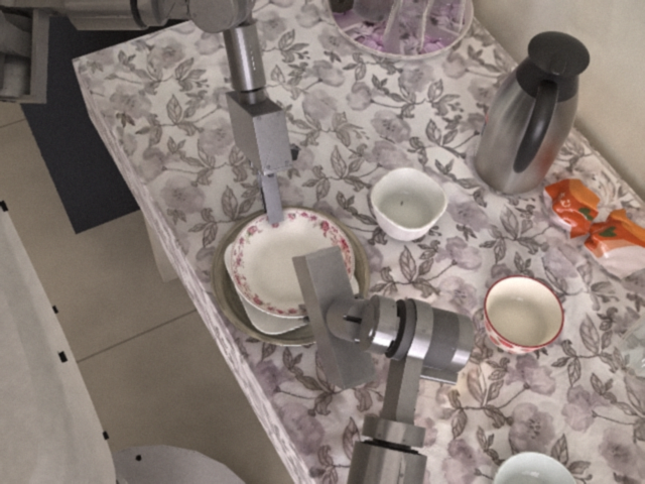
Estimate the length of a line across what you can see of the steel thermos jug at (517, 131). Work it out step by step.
True size: about 12.6 cm
Edges: (485, 117), (560, 150)
Apparent size = sqrt((560 - 485)^2 + (150 - 117)^2) = 82 px
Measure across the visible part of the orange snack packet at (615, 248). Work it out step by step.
True size: about 9.0 cm
Edges: (599, 265), (638, 225)
Apparent size = sqrt((638 - 599)^2 + (265 - 225)^2) = 56 px
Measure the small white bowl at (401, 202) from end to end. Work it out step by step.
True size: about 11.3 cm
Edges: (380, 227), (431, 177)
Apparent size = sqrt((431 - 380)^2 + (227 - 177)^2) = 71 px
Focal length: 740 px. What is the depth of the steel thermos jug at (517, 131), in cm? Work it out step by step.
Depth = focal length * true size / apparent size = 740 * 12.6 / 82 = 113.7 cm
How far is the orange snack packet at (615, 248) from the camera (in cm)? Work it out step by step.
Depth = focal length * true size / apparent size = 740 * 9.0 / 56 = 118.9 cm
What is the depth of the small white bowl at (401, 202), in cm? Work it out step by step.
Depth = focal length * true size / apparent size = 740 * 11.3 / 71 = 117.8 cm
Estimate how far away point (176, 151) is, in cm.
125.2
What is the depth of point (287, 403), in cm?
103.8
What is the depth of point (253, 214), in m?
1.16
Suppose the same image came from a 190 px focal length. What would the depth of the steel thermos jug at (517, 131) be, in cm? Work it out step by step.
Depth = focal length * true size / apparent size = 190 * 12.6 / 82 = 29.2 cm
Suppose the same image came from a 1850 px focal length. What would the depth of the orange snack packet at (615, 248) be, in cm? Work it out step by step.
Depth = focal length * true size / apparent size = 1850 * 9.0 / 56 = 297.3 cm
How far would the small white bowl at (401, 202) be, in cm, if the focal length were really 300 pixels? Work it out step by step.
Depth = focal length * true size / apparent size = 300 * 11.3 / 71 = 47.7 cm
